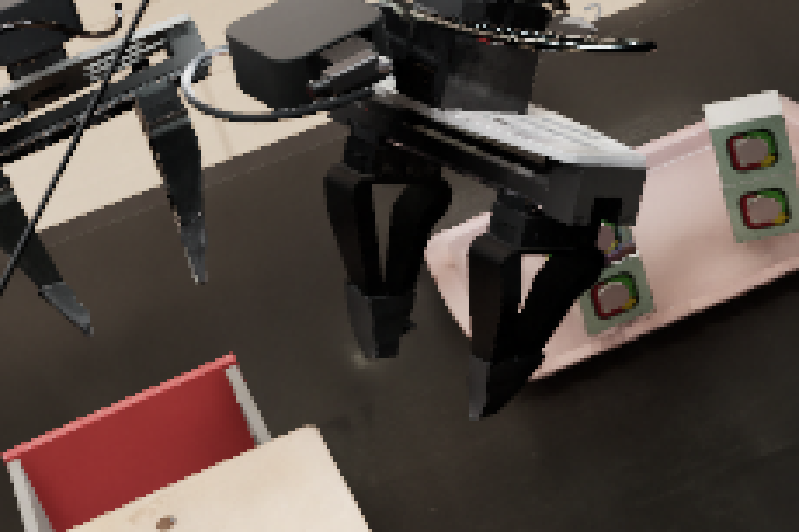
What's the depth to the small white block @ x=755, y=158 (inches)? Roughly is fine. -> 40
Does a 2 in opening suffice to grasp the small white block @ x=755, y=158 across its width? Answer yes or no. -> Yes.
